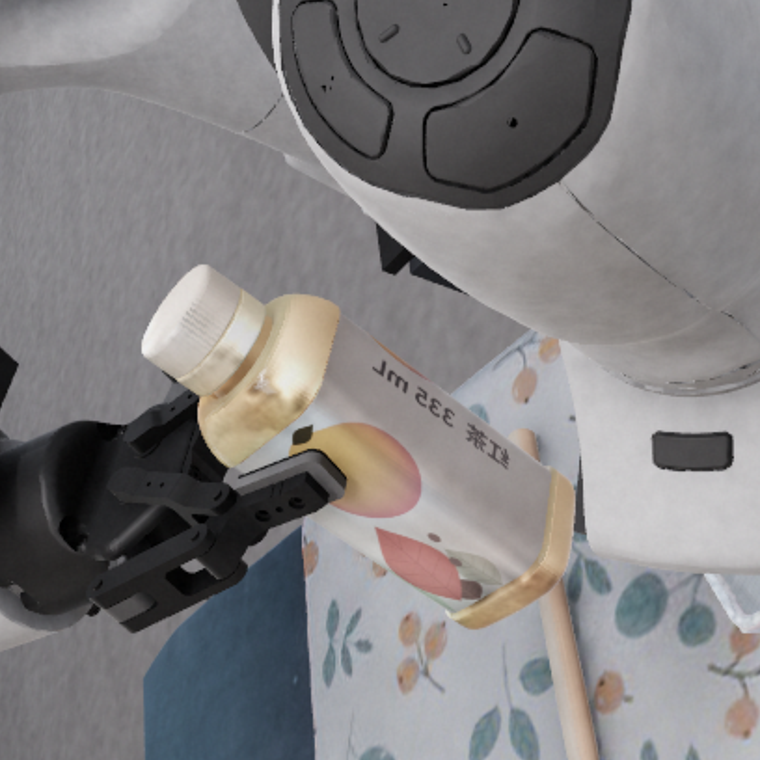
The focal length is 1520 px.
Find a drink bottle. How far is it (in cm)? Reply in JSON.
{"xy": [436, 494], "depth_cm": 56.3}
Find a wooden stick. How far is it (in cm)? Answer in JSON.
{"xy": [574, 732], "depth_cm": 74.0}
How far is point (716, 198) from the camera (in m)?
0.290
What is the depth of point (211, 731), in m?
1.082
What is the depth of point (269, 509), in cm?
55.9
